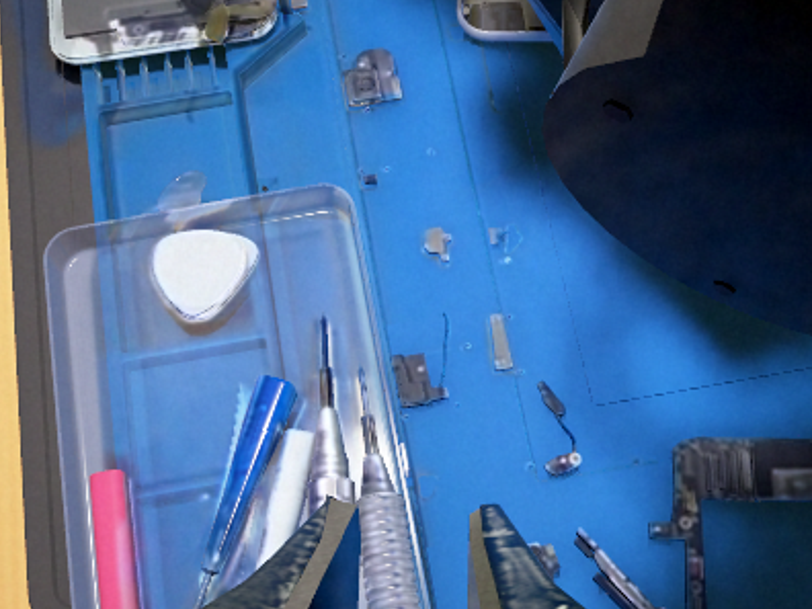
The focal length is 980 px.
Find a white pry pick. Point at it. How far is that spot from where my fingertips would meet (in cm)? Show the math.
Where the fingertips would meet: at (408, 496), depth ≈ 14.5 cm
White pry pick: at (185, 275), depth ≈ 29.6 cm
Ahead = object depth − fingertip depth = 29.6 − 14.5 = 15.1 cm
Right of the fingertips ≈ -6.9 cm
Down from the fingertips ≈ -5.8 cm
Distance = √(ahead² + right² + down²) = √(15.1² + (-6.9)² + (-5.8)²) = 17.6 cm
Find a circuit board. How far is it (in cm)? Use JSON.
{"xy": [792, 460], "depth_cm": 28.3}
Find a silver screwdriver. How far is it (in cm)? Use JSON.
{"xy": [380, 579], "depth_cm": 25.7}
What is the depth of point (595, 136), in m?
0.11
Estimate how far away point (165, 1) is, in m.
0.32
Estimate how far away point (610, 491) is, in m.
0.29
